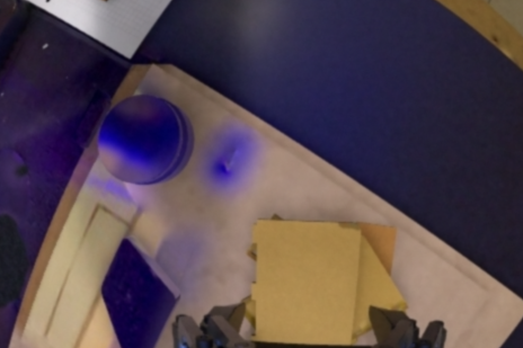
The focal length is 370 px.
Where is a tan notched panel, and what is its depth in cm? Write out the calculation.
Location: (297, 284)
Opposite edges: (256, 280), (357, 284)
Size in pixels = √((357 - 256)² + (284 - 280)²) = 101 px
Physical size ≈ 7.0 cm
Depth = focal length × physical size / size in pixels = 370 × 7.0 / 101 = 25.6 cm
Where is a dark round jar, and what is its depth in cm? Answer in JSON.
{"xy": [142, 154], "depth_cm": 22.0}
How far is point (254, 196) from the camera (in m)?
0.257
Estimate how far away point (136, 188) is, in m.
0.257
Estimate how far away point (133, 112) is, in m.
0.219
